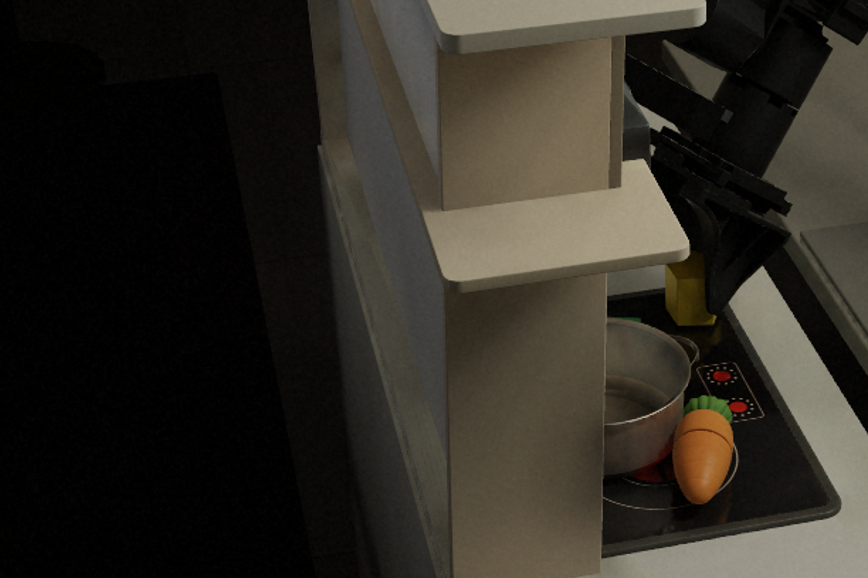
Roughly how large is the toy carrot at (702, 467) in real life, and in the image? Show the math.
Physical size ≈ 4.8 cm
Endpoints: (702, 431), (702, 504)
Apparent size = 504 - 431 = 73 px
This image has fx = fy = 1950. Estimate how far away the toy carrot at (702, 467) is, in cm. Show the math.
Distance from the camera = focal length · physical size / apparent size = 1950 · 4.8 / 73 = 128.2 cm
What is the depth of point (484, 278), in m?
0.961
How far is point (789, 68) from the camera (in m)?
1.323
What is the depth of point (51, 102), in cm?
289.1
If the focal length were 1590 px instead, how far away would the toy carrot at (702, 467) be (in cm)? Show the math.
Distance from the camera = focal length · physical size / apparent size = 1590 · 4.8 / 73 = 104.5 cm
